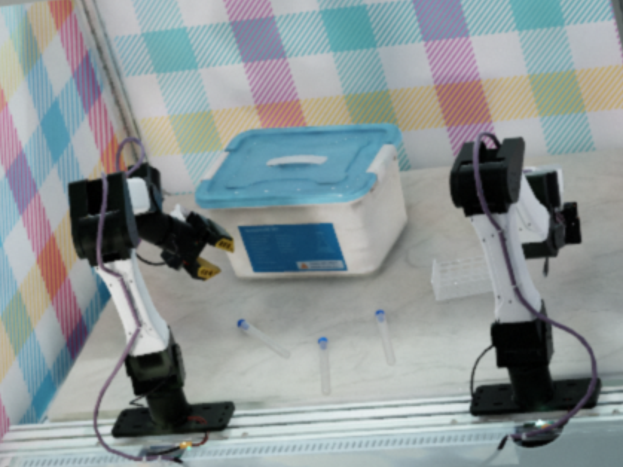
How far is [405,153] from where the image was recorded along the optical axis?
4763mm

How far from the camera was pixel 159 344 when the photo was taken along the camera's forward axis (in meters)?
4.12

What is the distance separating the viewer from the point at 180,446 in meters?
4.16

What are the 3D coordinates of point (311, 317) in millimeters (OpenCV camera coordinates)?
(0, 143, 4408)

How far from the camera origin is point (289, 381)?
4.25m

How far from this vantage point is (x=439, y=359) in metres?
4.19

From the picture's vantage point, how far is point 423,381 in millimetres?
4149

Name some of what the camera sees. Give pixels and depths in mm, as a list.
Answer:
- blue storage box lid [335, 170]: 4446 mm
- clear test tube rack [470, 278]: 4326 mm
- white plastic storage box [302, 235]: 4467 mm

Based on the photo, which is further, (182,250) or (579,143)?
(579,143)

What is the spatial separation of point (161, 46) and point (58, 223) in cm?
41.1

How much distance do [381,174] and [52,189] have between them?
0.60 metres

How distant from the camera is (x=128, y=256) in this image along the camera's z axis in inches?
157.56

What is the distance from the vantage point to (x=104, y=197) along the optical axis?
3.96m

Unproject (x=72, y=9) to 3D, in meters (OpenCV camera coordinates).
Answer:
(-0.437, -0.408, 4.724)

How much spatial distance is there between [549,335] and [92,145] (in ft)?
3.81

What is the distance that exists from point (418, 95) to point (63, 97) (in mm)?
641

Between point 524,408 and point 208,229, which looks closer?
point 524,408

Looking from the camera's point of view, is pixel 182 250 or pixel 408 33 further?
pixel 408 33
